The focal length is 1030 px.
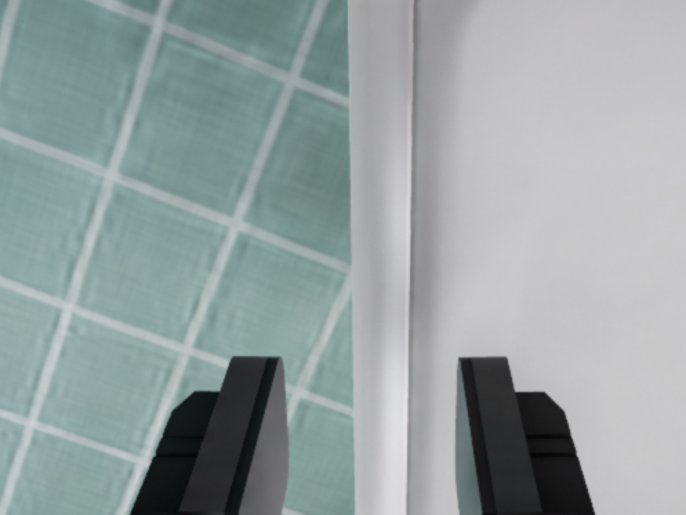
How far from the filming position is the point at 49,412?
0.347 metres

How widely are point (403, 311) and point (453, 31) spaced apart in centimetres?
4.4

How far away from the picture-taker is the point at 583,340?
162 millimetres

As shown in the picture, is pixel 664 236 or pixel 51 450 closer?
pixel 664 236

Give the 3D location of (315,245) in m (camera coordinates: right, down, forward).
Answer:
(-0.008, -0.004, 0.315)

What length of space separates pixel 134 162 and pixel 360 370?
0.160 metres

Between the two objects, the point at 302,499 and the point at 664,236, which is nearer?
the point at 664,236

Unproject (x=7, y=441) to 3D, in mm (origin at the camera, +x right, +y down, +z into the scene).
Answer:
(-113, 62, 353)

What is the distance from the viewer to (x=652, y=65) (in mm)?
143

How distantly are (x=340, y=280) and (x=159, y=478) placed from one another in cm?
19.8

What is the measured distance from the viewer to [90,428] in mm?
349

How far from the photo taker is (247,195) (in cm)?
31.0

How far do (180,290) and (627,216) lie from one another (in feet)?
0.646

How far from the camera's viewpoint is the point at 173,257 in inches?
12.60

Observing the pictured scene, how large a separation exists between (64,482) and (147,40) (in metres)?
0.159

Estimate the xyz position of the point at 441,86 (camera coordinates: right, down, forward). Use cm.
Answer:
(1.4, -2.4, 14.6)

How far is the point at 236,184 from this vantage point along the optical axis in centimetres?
30.9

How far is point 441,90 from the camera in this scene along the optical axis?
0.480 feet

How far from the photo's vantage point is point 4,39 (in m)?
0.295

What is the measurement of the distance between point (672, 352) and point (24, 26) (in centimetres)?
20.8
